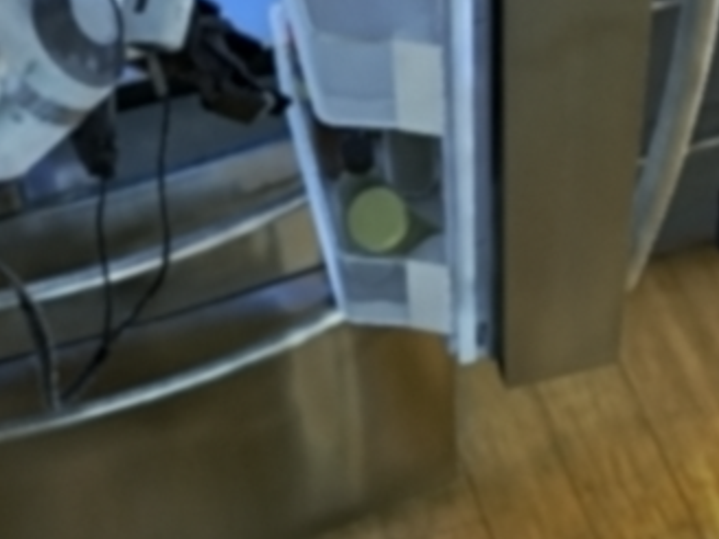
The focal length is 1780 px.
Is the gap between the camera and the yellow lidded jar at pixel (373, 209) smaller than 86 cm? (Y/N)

N

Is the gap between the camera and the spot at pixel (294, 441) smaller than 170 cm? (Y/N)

N

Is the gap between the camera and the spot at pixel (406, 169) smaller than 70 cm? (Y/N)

N

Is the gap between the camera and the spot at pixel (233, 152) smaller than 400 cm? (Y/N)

Y

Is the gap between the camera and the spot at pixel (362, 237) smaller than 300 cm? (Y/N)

Y

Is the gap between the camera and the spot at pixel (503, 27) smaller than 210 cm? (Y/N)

Y

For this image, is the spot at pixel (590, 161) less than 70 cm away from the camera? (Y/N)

N

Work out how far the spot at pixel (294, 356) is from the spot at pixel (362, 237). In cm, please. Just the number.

66

